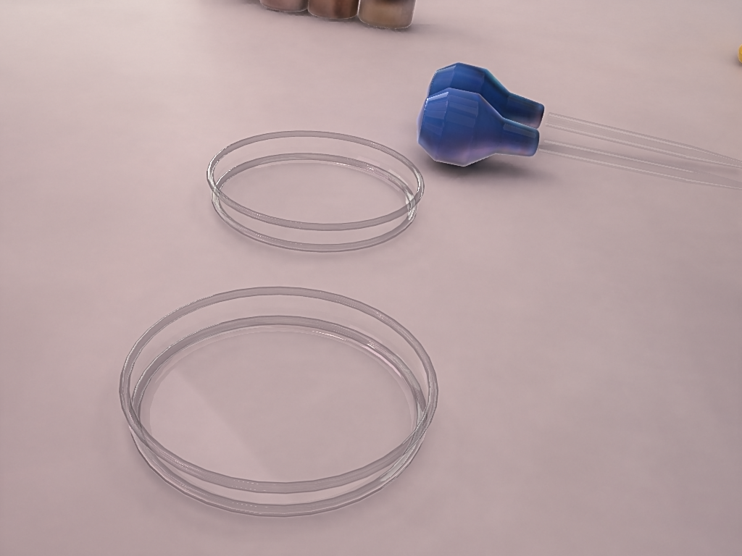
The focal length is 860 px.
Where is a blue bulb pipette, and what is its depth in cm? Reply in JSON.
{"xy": [460, 120], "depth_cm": 37.5}
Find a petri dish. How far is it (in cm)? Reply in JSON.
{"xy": [282, 443], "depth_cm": 23.2}
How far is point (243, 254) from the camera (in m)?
0.314
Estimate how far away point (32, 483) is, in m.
0.215
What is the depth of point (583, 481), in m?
0.232
